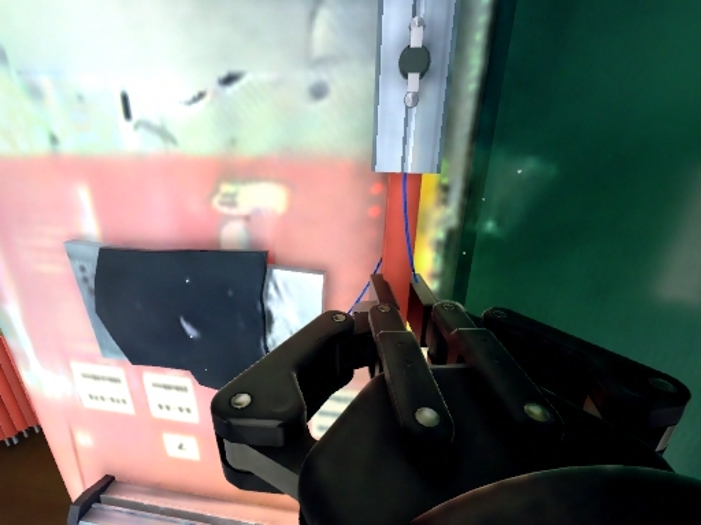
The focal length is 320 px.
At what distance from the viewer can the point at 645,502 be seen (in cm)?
3.7

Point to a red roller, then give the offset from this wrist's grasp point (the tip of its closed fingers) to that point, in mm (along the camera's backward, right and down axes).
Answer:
[4, 413], offset (-360, -598, 236)

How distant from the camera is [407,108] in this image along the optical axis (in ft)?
0.41

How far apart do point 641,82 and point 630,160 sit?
0.114ft

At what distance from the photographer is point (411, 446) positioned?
0.230ft

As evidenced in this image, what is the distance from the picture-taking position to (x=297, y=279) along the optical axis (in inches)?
7.59

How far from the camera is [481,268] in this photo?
19.0 centimetres

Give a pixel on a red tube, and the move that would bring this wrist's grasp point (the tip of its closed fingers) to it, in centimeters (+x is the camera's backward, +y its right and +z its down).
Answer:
[393,263], offset (2.0, -0.3, -1.5)

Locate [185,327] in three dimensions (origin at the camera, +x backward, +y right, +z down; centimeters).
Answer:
(-21.1, -10.8, 4.3)

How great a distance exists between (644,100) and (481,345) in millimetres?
151

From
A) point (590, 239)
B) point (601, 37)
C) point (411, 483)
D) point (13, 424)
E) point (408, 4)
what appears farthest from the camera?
point (13, 424)

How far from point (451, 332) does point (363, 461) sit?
57 mm

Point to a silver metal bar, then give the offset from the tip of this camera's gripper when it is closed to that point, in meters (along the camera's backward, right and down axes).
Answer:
(404, 86), offset (0.051, -0.003, -0.083)

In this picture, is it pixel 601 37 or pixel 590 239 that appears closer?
pixel 601 37

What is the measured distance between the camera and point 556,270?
0.604 feet

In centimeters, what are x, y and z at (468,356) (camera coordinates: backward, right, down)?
(-9.7, 3.6, 2.8)

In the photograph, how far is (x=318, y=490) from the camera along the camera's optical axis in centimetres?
6.4

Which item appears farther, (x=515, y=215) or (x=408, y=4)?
(x=515, y=215)

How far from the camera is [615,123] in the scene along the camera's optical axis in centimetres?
15.6

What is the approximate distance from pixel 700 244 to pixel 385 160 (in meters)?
0.18
